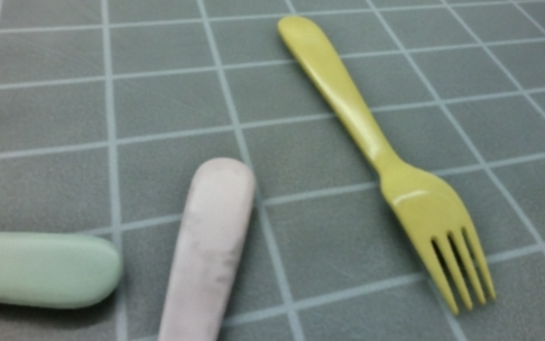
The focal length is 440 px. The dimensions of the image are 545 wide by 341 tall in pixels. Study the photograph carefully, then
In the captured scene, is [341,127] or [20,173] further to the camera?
[341,127]

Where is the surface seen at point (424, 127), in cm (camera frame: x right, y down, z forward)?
(6.6, -1.9, 18.7)

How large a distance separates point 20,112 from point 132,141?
4.6 cm

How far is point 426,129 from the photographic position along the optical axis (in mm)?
186

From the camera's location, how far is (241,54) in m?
0.208

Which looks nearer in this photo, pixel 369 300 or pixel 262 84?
pixel 369 300

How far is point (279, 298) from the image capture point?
0.133 meters

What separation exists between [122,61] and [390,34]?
0.137 metres

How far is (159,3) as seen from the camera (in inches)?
9.02

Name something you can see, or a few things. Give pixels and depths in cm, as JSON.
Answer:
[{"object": "yellow fork", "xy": [427, 215], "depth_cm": 14.0}]

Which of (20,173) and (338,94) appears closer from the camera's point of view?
(20,173)

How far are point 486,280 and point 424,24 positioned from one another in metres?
0.157

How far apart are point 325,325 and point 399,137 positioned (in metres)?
0.089

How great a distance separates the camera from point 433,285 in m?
0.139

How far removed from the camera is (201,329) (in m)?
0.119

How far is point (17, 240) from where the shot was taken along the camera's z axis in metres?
0.130

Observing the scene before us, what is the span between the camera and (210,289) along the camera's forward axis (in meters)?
0.125

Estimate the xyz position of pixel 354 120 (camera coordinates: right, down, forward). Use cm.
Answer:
(3.4, -2.0, 17.7)
